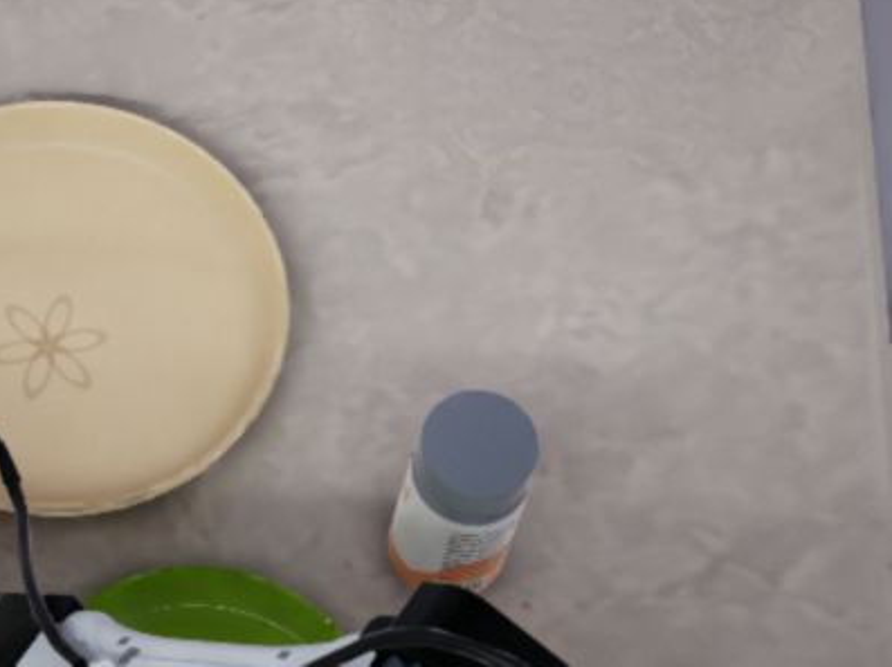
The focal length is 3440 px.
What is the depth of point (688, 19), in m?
1.641
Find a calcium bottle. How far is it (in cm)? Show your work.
Position in the image: (466, 463)
Opposite edges: (457, 511), (496, 393)
Size in the image = √((496 − 457)² + (511 − 393)²) = 124 px
Physical size ≈ 5.2 cm
Depth = focal length × physical size ÷ size in the image = 3440 × 5.2 ÷ 124 = 144.3 cm
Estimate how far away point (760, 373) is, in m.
1.551
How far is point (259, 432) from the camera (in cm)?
151.1
